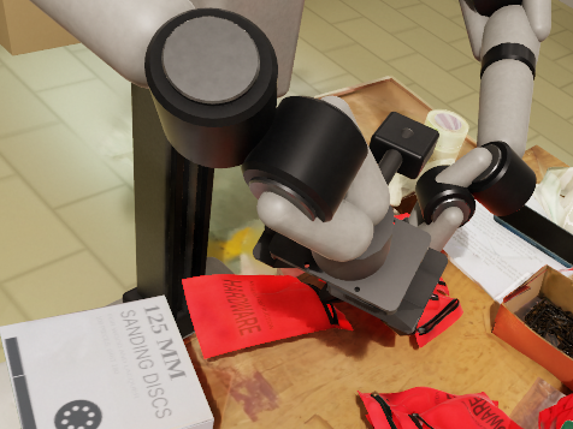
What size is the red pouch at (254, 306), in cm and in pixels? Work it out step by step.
Real size ≈ 15.6 cm
Edge pixels: (191, 319), (318, 294)
Size in pixels = √((318 − 191)² + (319 − 294)²) = 129 px
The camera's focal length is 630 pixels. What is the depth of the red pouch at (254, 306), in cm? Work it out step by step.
Distance = focal length × real size / size in pixels = 630 × 15.6 / 129 = 76.2 cm
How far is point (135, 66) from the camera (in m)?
0.317
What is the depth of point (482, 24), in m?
0.778
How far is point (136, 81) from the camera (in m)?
0.328
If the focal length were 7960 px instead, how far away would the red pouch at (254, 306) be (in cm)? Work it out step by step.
Distance = focal length × real size / size in pixels = 7960 × 15.6 / 129 = 962.6 cm
